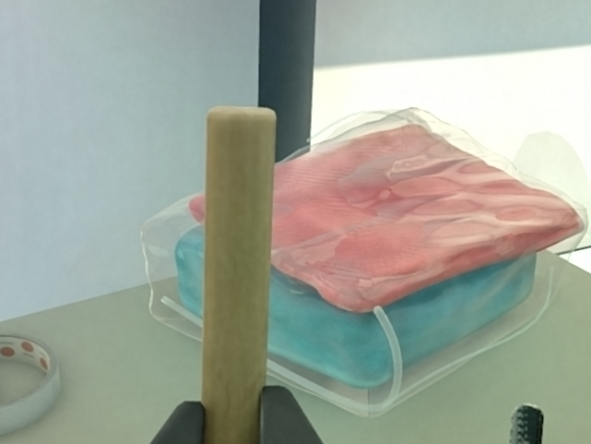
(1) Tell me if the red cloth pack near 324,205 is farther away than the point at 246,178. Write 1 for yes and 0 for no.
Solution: 1
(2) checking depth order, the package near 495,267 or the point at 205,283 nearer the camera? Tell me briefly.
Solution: The point at 205,283.
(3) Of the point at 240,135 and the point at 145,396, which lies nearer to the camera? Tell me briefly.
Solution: It's the point at 240,135.
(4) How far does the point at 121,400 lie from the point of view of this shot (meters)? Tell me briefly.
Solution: 0.55 m from the camera.
